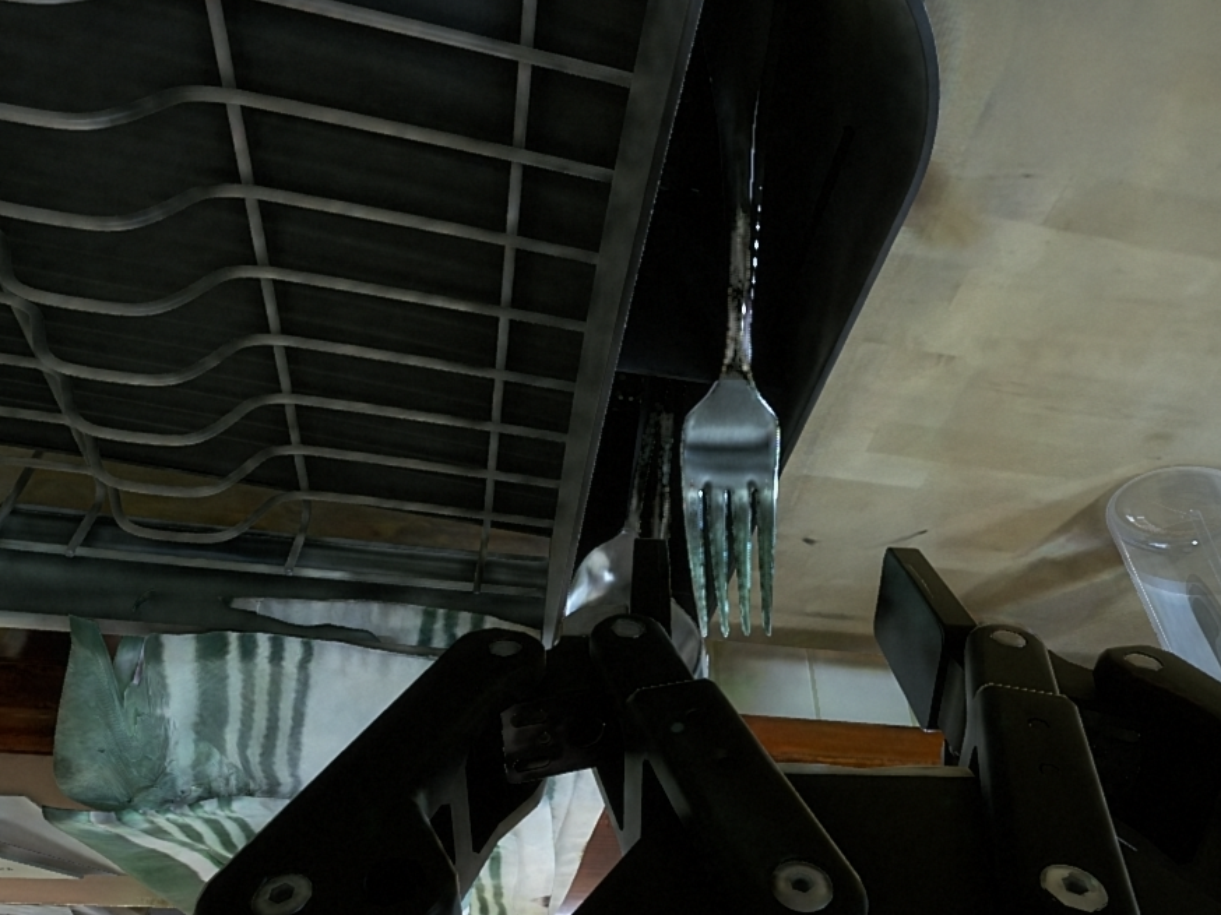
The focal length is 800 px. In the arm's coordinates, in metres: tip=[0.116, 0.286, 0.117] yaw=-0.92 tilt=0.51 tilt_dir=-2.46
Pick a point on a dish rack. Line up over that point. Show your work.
Dish rack: pixel (42, 558)
Going straight down, the gripper lands at: (749, 393)
Error right in the image ~ -0.290 m
Error up in the image ~ -0.158 m
Image right, in the arm's axes = (cos(yaw), sin(yaw)) = (cos(-0.92), sin(-0.92)) = (0.606, -0.796)
Image up, in the arm's axes = (-sin(yaw), cos(yaw)) = (0.796, 0.606)
Move = error right * image right + error up * image up = -0.290 * (0.606, -0.796) + (-0.158) * (0.796, 0.606) = (-0.302, 0.135) m
New position = tip + move = (0.116, 0.286) + (-0.302, 0.135) = (-0.186, 0.421) m
Length of the move = sqrt((-0.302)**2 + 0.135**2) = 0.331 m
Already lined up (within 0.02 m)? 0.331 >= 0.02, so no
